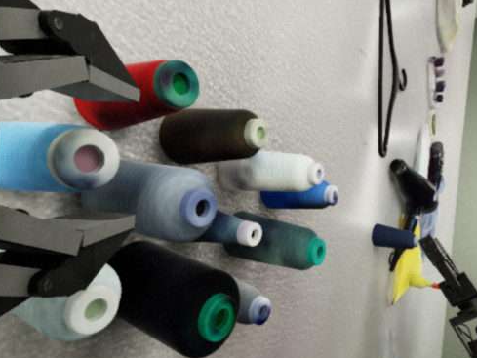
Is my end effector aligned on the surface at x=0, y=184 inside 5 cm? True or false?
False.
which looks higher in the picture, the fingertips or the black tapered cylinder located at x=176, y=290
The fingertips.
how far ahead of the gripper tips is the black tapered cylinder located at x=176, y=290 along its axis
2 in.
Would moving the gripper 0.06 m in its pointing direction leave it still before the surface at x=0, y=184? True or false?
False.
